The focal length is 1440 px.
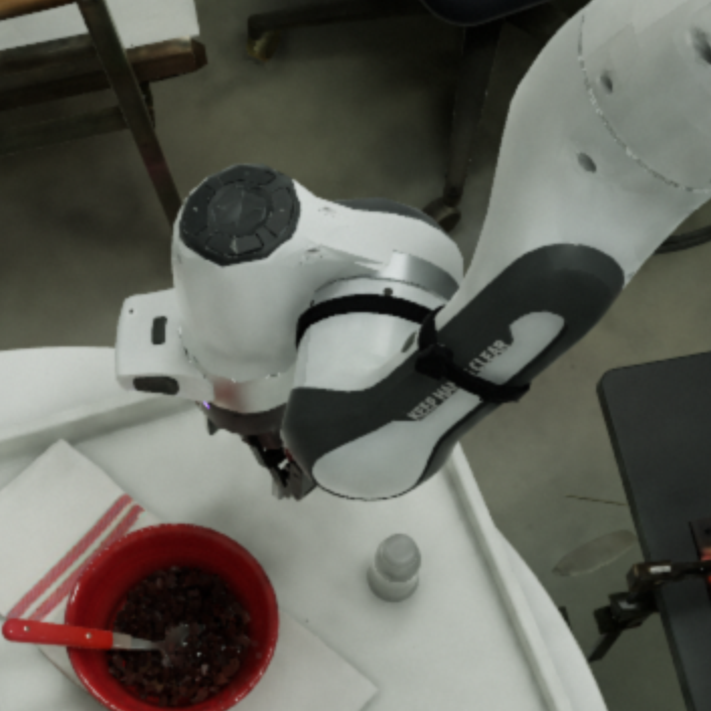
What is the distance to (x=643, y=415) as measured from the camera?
3.966ft

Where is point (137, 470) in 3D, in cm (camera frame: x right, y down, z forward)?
(-18.5, 9.8, 122.5)

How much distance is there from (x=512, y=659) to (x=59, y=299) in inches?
45.91

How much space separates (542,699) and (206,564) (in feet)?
0.966

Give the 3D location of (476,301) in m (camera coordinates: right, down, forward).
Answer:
(0.061, -0.027, 0.729)

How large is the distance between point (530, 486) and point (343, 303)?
123.5cm

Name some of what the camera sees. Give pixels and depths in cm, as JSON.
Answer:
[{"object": "red handled spoon", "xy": [75, 637], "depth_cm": 108.0}, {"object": "red bowl", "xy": [101, 597], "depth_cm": 113.6}]

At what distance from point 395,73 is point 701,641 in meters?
1.431

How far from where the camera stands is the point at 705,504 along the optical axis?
1175 mm

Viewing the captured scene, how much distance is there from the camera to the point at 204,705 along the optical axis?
1.097 meters

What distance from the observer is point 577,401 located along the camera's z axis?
6.903 feet

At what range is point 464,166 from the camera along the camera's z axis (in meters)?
2.151

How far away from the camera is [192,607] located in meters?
1.155

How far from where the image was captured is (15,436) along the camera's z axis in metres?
1.204

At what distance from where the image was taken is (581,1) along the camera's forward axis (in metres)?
2.459
